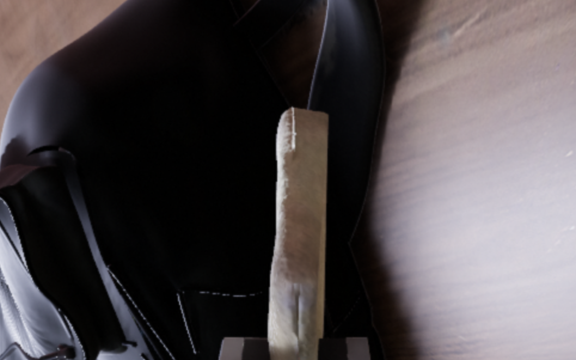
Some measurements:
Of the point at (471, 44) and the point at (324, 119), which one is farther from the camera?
point at (471, 44)
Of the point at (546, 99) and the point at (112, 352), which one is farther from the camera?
point at (112, 352)
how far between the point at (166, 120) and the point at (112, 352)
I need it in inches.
5.7
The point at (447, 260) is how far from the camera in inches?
15.8
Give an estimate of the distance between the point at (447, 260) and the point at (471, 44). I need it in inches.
5.0
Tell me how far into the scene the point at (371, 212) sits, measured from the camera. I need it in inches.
17.4
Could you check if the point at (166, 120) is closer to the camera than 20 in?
Yes.
